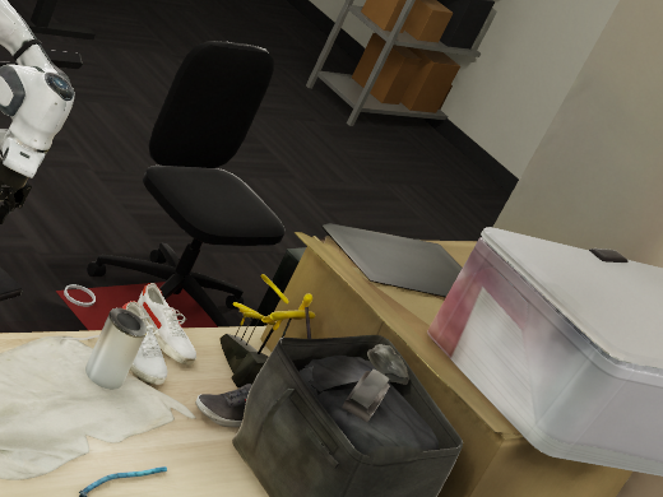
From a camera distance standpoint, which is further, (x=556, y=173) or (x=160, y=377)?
(x=556, y=173)

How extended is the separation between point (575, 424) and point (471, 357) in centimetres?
30.0

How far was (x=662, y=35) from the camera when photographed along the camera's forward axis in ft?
11.606

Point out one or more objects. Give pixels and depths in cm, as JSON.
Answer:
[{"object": "dark grey panel", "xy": [429, 263], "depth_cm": 361.5}, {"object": "white cream cloth", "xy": [37, 428], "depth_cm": 290.7}, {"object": "plastic bin", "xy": [626, 356], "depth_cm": 289.7}]

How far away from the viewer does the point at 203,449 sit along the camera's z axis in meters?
3.105

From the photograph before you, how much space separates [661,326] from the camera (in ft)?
10.140

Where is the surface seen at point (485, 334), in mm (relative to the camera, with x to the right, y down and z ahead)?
(340, 191, 3145)

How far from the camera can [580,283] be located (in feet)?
10.218

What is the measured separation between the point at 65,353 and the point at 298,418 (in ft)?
1.949

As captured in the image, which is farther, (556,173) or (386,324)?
(556,173)

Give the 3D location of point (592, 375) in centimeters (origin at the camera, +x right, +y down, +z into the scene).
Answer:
(53.6, 26.1, 293.4)

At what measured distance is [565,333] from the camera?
298.4 centimetres

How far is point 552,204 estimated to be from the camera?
3.771 metres

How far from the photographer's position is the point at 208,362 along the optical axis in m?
3.416

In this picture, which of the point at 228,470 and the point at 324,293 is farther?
the point at 324,293

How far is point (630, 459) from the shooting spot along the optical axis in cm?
311.0

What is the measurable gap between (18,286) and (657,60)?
5.465ft

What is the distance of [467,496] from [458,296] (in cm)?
44.6
